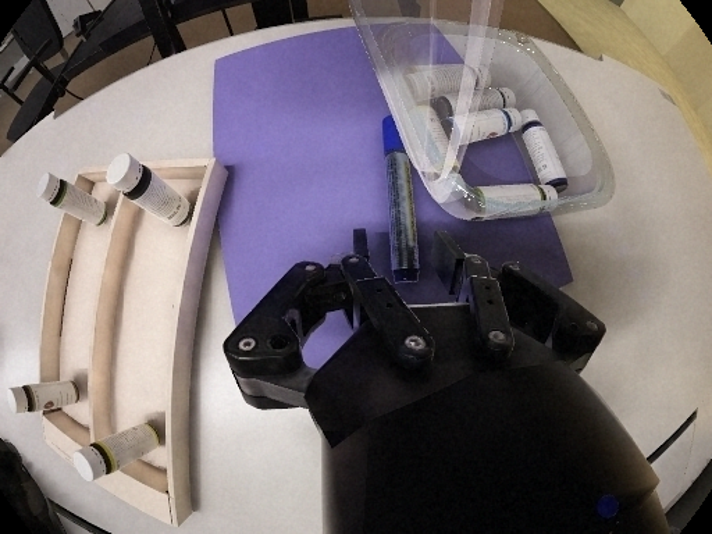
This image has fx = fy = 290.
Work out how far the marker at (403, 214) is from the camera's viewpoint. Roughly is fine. about 18 cm
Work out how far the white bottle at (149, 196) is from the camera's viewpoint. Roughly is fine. about 14 cm
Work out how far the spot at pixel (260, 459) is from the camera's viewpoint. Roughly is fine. about 17 cm
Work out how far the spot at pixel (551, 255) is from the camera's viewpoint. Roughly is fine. about 20 cm
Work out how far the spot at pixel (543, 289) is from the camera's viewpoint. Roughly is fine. about 10 cm
